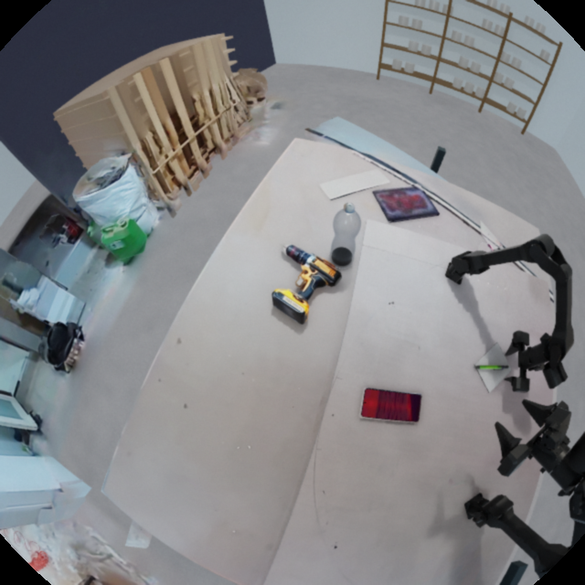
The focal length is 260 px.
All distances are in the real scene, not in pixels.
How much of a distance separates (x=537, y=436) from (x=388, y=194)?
978 millimetres

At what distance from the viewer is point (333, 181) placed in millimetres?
1022

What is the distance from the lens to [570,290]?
1.163 feet

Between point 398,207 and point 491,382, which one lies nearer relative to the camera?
point 491,382

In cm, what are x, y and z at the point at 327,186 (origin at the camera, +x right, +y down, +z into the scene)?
(14.5, -43.4, 100.7)

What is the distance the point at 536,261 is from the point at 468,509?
0.689 m

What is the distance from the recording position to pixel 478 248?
2.781 ft

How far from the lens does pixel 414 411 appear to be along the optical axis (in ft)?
1.940

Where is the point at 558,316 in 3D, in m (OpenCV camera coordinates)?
(0.632, 0.057, 0.386)

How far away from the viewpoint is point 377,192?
986 mm

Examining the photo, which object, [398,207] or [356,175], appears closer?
[398,207]

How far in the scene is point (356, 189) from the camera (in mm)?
996

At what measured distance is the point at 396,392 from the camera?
2.032ft

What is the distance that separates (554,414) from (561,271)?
32.1 cm

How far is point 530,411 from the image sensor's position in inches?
12.80

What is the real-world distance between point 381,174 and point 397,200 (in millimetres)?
177

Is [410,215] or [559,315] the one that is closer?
[559,315]
